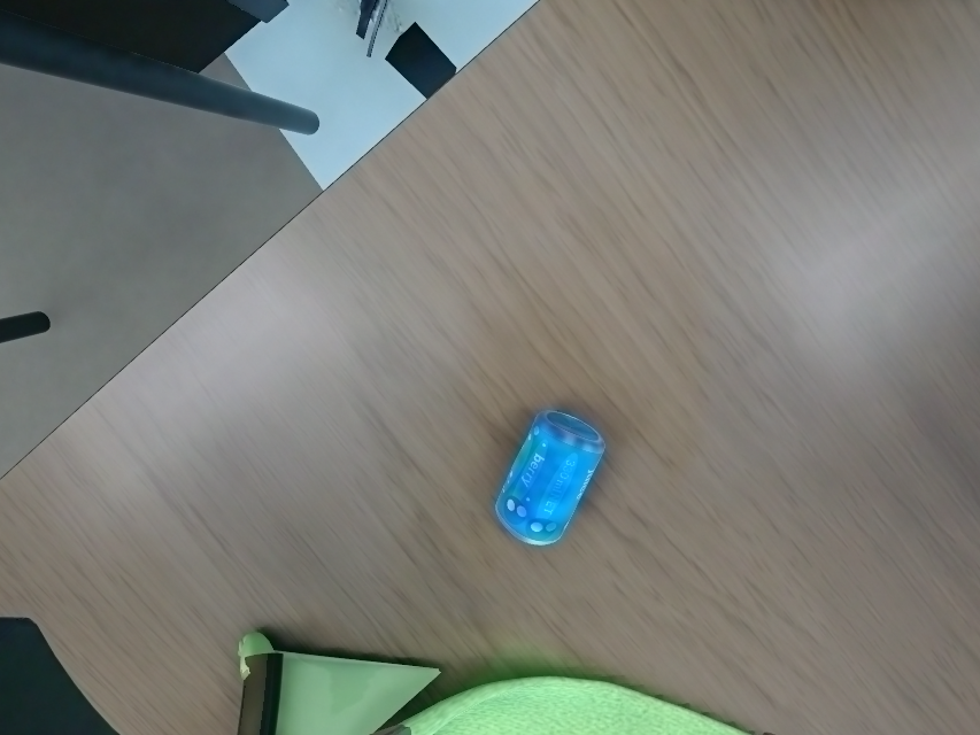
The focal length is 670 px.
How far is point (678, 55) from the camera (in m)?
0.177
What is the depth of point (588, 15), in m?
0.176
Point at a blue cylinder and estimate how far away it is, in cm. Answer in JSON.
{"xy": [560, 461], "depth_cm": 18.3}
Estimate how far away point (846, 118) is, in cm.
17.9
